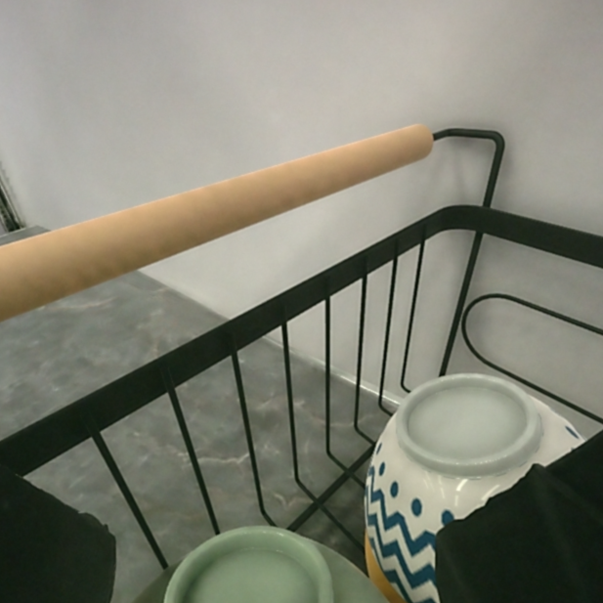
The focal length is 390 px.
**Question:** The surface at (476, 225): how much farther than the black wire basket at (296, 185) in m? No need to be exact. Use a full sentence.
**Answer:** The surface at (476, 225) is farther from the camera than the black wire basket at (296, 185) by 0.08 m.

**Question:** Is the surface at (223, 535) farther from the camera than the surface at (77, 417)? Yes or no?
**Answer:** yes

**Question:** Which one's further back, the surface at (153, 331) or the surface at (191, 200)? Use a full sentence.
**Answer:** Of the surface at (153, 331) and the surface at (191, 200), the camera is farther from the surface at (153, 331).

**Question:** How far is the black wire basket at (296, 185) to the surface at (223, 535) in m? No need to be exact. Use a full sentence.
**Answer:** The estimated distance from the surface at (223, 535) to the black wire basket at (296, 185) is 0.13 m.

**Question:** Need to know the nearer one: the surface at (150, 418) or the surface at (144, 253). Use a full sentence.
**Answer:** Weighing the surface at (150, 418) against the surface at (144, 253) for camera distance, the nearer is the surface at (144, 253).

**Question:** Can you estimate how far the surface at (476, 225) is from the surface at (153, 331) in m? No need to be exact. Use a full sentence.
**Answer:** The vector from the surface at (153, 331) to the surface at (476, 225) has a length of 0.32 m.

